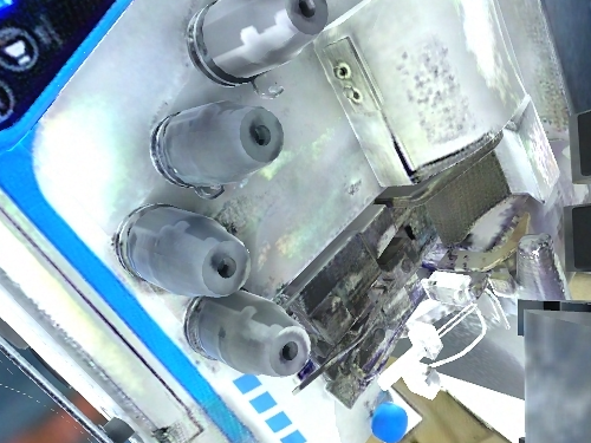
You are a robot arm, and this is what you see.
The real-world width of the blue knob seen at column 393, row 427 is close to 1.6 cm.
